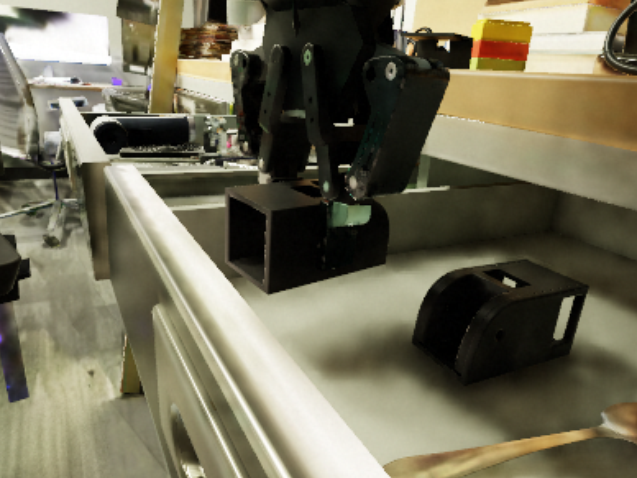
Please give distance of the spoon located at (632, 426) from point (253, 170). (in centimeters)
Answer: 31.4 centimetres
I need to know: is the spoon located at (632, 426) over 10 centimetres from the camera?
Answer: yes
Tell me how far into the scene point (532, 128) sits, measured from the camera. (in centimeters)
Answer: 32.0 centimetres
